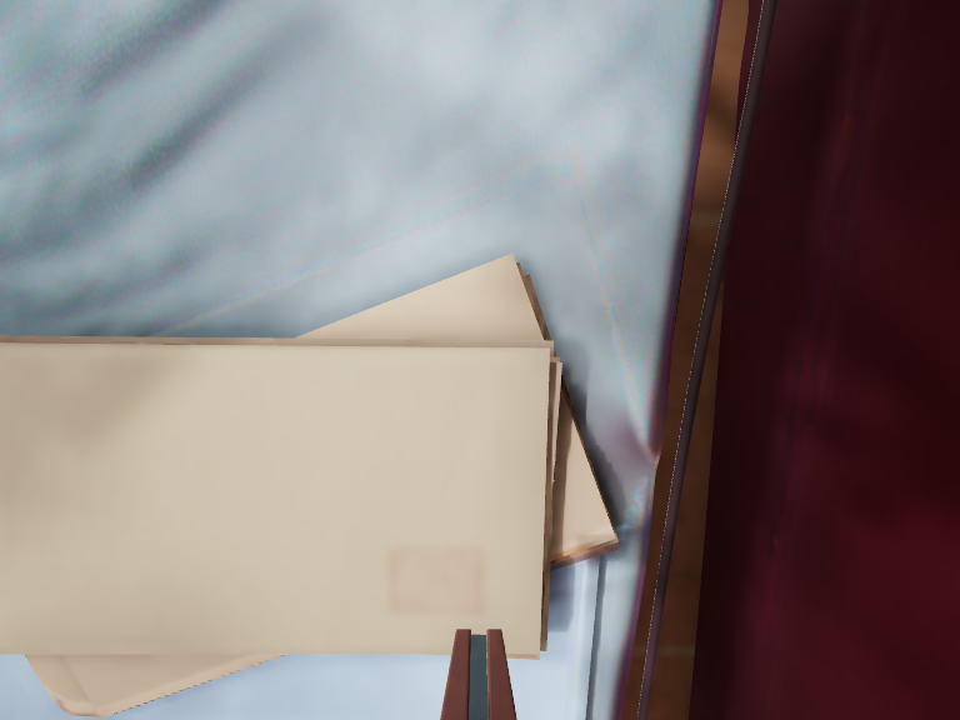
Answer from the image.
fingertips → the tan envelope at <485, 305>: 11.6 centimeters
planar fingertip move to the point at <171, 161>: left: 11.3 centimeters, up: 15.2 centimeters
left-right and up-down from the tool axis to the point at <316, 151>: left: 6.0 centimeters, up: 15.5 centimeters
